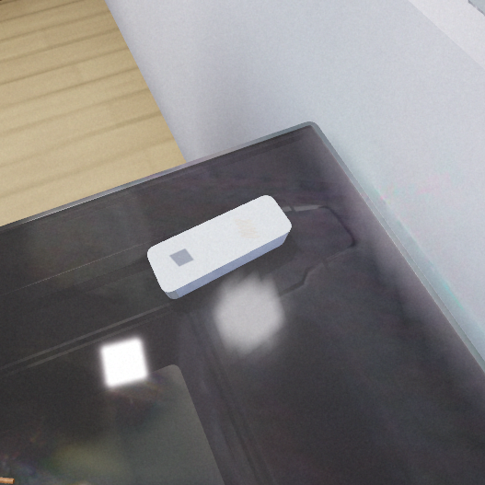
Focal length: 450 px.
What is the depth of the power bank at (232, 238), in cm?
53.2
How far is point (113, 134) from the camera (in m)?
1.807
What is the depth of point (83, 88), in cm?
195.0
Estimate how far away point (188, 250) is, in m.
0.513
